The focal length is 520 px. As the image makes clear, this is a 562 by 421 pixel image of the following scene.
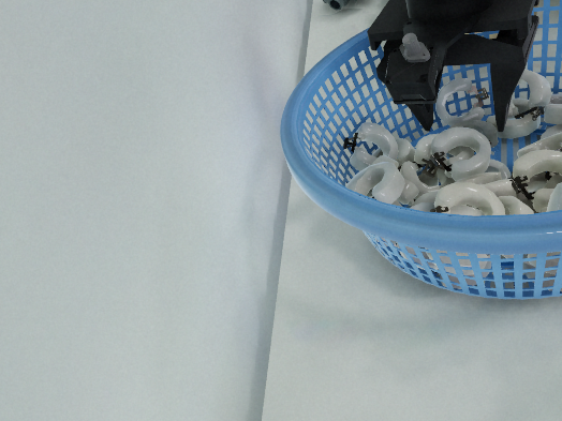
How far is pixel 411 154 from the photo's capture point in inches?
16.02

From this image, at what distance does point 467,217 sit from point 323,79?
0.198 meters

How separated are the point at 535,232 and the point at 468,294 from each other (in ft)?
0.338

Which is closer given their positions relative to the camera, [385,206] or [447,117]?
[385,206]

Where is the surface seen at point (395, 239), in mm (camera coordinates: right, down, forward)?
(57, 14, 263)

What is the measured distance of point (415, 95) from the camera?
0.994 feet

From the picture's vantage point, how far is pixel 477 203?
319mm

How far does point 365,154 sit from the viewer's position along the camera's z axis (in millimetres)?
402

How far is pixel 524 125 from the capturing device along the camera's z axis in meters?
0.415

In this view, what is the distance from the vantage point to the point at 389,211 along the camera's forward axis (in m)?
0.263

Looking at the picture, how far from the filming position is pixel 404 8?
1.240 ft

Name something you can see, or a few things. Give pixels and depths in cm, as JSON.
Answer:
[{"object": "blue plastic basket", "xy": [382, 216], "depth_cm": 26.2}]

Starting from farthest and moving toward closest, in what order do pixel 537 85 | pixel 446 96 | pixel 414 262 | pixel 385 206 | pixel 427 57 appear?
pixel 446 96 → pixel 537 85 → pixel 414 262 → pixel 427 57 → pixel 385 206

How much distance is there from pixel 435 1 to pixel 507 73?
0.066 metres

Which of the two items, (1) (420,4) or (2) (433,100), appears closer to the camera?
(2) (433,100)

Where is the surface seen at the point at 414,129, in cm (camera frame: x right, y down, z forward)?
(11.8, -7.2, 46.4)

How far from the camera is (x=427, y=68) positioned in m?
0.288

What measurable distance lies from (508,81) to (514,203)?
91mm
